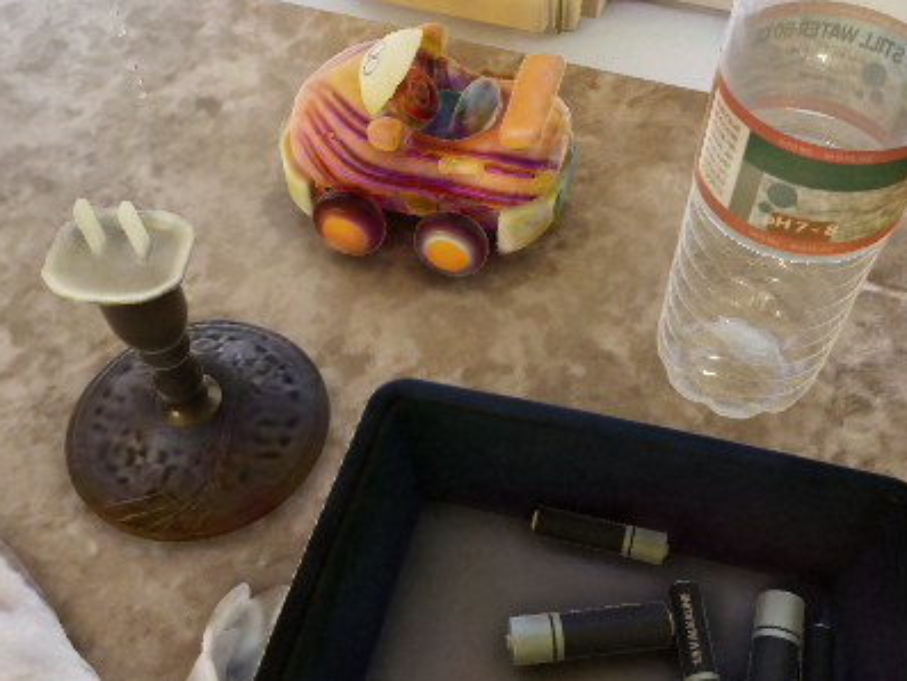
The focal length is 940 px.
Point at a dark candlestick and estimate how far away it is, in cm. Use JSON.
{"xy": [241, 419], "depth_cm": 32.9}
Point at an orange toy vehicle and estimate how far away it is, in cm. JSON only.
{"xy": [471, 156], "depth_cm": 36.1}
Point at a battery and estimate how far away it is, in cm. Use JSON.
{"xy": [547, 629], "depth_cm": 28.0}
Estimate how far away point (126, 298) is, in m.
0.259
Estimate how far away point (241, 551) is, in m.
0.316
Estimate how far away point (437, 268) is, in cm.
38.1
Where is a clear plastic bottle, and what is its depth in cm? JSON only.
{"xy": [800, 213], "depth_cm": 25.7}
